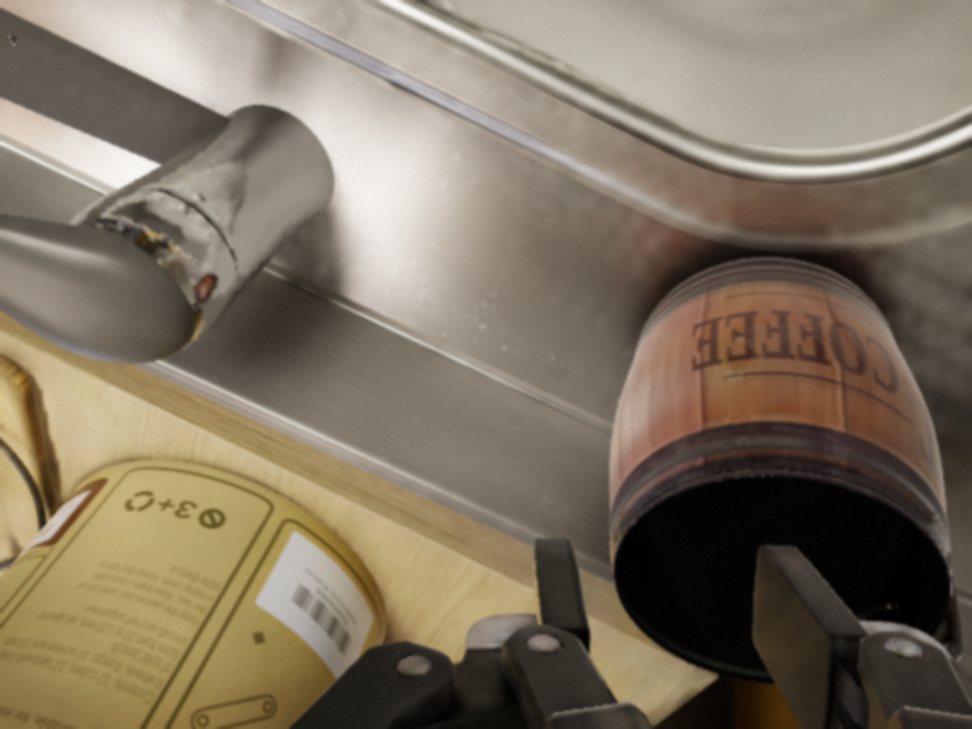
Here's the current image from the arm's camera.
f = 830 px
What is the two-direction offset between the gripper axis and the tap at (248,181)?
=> 10.7 cm to the left, then 8.2 cm up
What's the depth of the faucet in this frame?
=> approx. 24.5 cm
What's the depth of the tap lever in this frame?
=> approx. 20.5 cm
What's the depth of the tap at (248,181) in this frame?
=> approx. 24.6 cm
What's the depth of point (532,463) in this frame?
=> approx. 30.7 cm
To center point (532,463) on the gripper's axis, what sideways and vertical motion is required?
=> 2.0 cm to the left, then 1.9 cm down
